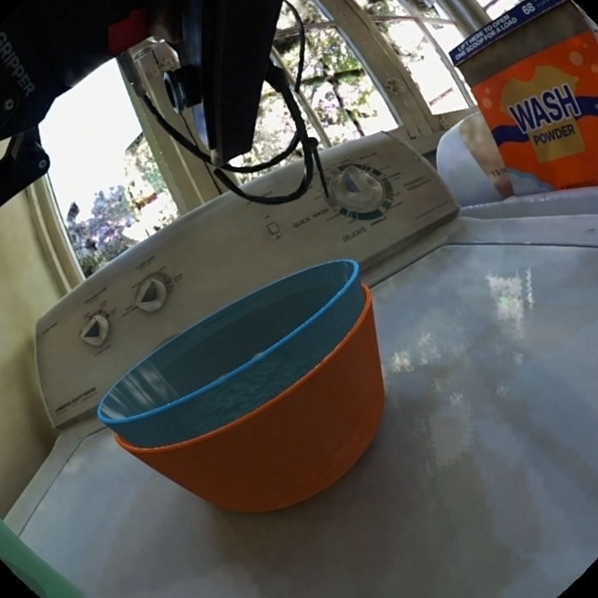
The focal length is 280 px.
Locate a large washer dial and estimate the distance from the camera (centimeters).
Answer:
[344,181], 31.7 centimeters

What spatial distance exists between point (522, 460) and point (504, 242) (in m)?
0.229

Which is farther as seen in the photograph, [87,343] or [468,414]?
[87,343]

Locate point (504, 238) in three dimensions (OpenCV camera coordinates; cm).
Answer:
(20.2, -5.8, 21.5)

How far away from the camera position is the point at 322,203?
322 mm

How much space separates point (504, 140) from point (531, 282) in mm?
307

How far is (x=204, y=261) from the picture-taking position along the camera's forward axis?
1.005 feet

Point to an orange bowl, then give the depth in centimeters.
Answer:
(321, 420), 6.4 centimeters

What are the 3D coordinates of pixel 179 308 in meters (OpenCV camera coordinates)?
(-0.135, 0.011, 0.292)

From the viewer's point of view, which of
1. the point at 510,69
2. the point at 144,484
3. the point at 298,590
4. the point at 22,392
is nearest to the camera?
the point at 298,590

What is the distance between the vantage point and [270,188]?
13.48 inches

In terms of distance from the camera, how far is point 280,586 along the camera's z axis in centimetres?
4.7

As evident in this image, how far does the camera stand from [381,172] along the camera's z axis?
1.098 feet

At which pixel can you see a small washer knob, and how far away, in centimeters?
(93, 327), 27.4 centimeters

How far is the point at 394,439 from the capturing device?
8.6 centimetres

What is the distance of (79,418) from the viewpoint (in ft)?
0.889

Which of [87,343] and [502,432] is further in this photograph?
[87,343]

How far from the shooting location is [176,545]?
0.228 ft

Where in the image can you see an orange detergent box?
(541,113)

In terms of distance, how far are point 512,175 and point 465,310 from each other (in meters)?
0.329

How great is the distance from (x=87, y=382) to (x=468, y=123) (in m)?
0.737
